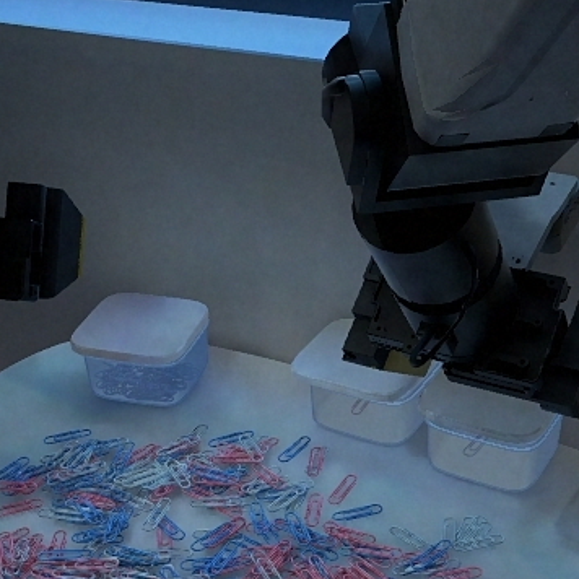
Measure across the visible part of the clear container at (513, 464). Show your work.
Actual size ≈ 7.9 cm
Edge pixels: (427, 456), (554, 452)
Apparent size = √((554 − 427)² + (456 − 452)²) = 127 px
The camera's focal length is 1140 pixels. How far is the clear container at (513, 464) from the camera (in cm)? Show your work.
Distance from the camera = focal length × actual size / apparent size = 1140 × 7.9 / 127 = 70.9 cm
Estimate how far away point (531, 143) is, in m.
0.415
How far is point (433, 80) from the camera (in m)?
0.385
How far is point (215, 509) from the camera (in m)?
0.683
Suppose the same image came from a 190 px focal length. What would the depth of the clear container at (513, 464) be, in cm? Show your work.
Distance from the camera = focal length × actual size / apparent size = 190 × 7.9 / 127 = 11.8 cm
